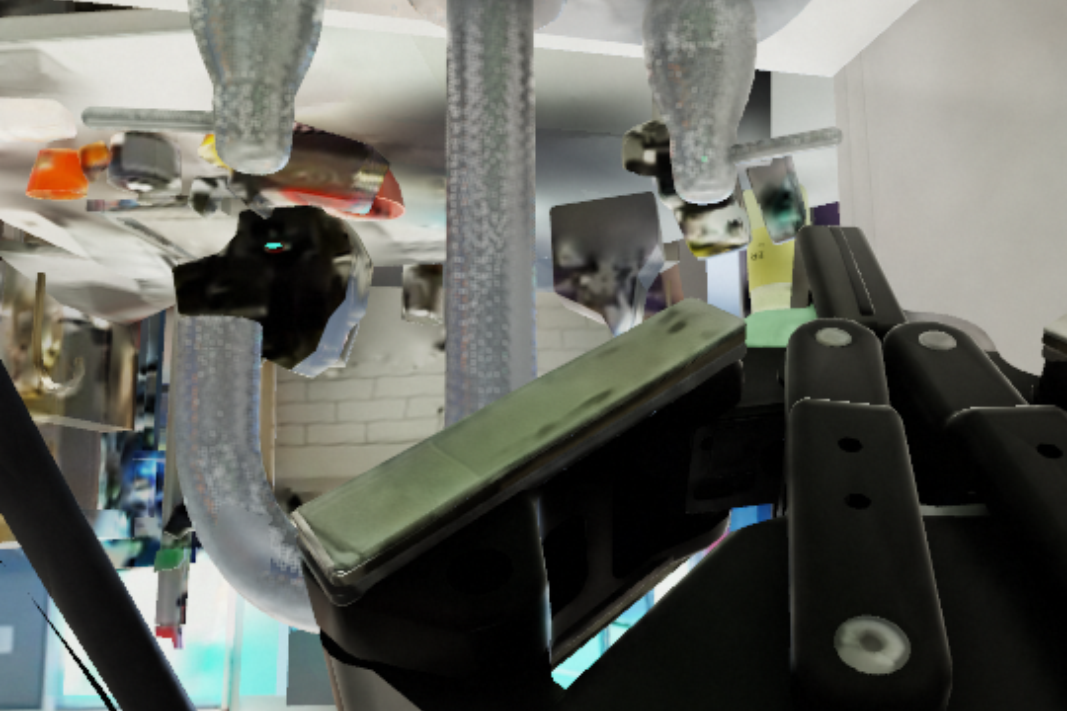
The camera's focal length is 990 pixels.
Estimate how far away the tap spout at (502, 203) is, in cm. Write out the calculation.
True size ≈ 1.9 cm
Edges: (446, 203), (535, 203)
Size in the image = 535 − 446 = 89 px
Depth = focal length × true size / size in the image = 990 × 1.9 / 89 = 21.1 cm
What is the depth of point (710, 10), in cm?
22.1
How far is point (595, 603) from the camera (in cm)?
11.6
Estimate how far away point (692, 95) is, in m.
0.223
